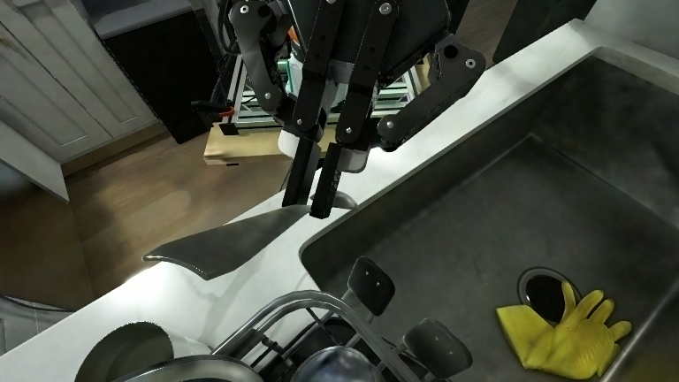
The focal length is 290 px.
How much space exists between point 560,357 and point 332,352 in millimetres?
469

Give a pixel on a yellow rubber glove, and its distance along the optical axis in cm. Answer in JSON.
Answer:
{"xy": [582, 350], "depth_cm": 47.9}

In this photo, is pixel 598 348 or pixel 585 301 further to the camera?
pixel 585 301

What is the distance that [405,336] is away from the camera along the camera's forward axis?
0.21 m

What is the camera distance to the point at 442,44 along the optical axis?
136 mm

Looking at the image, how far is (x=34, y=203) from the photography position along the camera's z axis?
1.11 metres

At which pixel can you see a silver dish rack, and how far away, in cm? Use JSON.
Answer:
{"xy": [364, 272], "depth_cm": 20.3}

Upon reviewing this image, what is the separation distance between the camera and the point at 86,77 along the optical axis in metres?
1.30

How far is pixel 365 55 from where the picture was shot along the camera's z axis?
13.3 cm

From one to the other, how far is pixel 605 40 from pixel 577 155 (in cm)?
25.3

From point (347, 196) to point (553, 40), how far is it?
63.6 centimetres

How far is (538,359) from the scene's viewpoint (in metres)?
0.48

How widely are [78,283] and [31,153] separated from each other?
68.5 cm

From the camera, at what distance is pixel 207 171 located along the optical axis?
1.61m

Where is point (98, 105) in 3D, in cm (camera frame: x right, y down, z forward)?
(-116.8, -41.4, 139.5)

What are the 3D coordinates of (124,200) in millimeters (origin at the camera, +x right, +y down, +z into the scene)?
(-1140, 49, 1524)

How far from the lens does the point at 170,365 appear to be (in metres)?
0.15

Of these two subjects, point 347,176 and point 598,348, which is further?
point 598,348

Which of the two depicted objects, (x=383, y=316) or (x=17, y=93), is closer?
(x=383, y=316)

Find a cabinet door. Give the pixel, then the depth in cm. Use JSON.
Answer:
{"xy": [106, 87], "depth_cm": 137.2}
